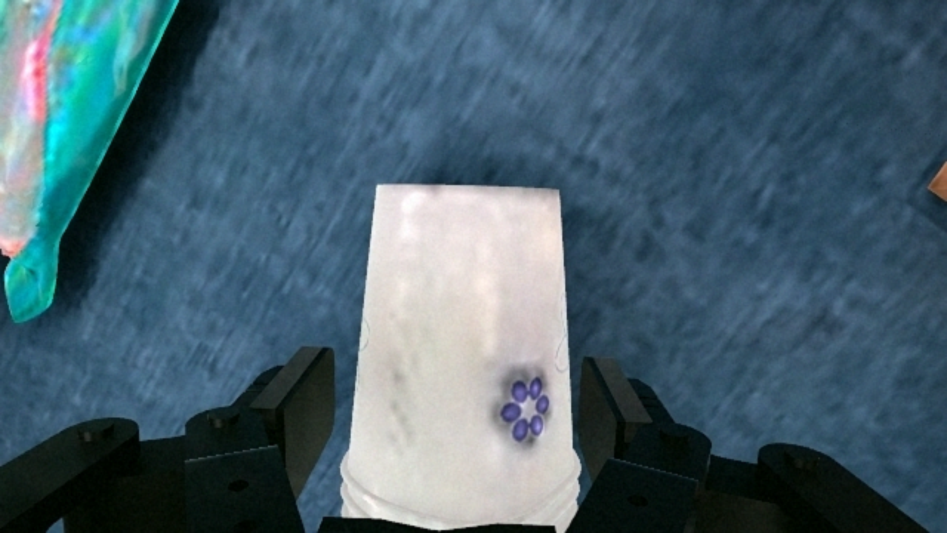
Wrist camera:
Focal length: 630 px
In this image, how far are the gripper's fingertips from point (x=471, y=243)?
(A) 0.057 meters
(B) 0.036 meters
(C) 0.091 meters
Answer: B
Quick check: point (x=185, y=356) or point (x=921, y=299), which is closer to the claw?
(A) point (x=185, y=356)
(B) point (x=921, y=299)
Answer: A
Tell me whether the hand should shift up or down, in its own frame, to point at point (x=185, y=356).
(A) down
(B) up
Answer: A
